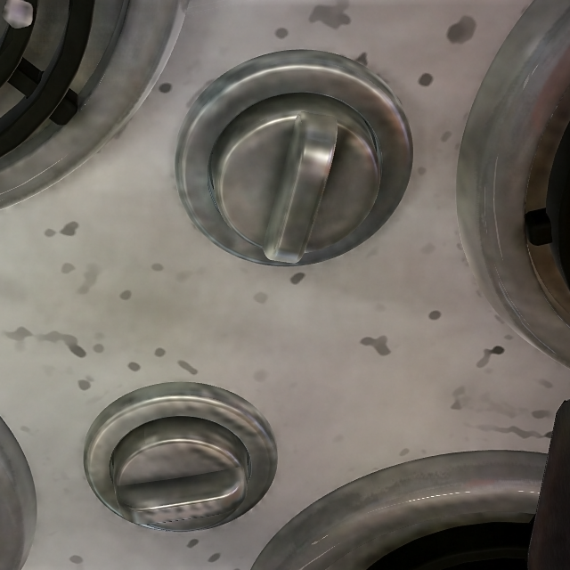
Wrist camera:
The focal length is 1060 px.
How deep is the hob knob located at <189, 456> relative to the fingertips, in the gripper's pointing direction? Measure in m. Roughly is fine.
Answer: 0.15
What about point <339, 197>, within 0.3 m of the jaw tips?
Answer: Yes.
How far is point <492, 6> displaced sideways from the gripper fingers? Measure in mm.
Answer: right 64
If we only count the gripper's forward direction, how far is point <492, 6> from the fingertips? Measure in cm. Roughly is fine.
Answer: 14
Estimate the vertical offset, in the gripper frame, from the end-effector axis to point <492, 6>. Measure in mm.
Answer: up 15
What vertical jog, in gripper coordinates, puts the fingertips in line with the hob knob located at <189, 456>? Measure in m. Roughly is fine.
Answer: down 0.10
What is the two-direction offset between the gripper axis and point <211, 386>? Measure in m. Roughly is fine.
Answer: right 0.01, down 0.09
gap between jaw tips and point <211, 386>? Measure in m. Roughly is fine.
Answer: 0.18
